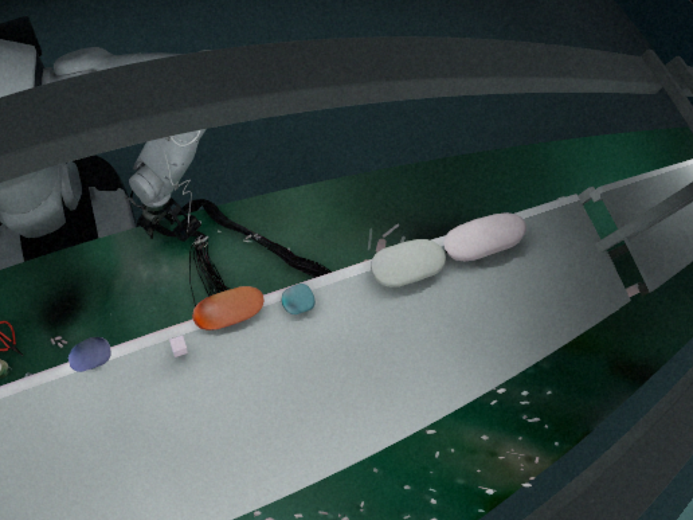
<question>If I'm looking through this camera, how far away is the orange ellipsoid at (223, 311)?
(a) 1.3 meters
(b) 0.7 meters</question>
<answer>b</answer>
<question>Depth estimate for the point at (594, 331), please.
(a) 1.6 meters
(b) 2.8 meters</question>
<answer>a</answer>
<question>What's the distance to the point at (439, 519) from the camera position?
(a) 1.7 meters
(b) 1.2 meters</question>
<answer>b</answer>
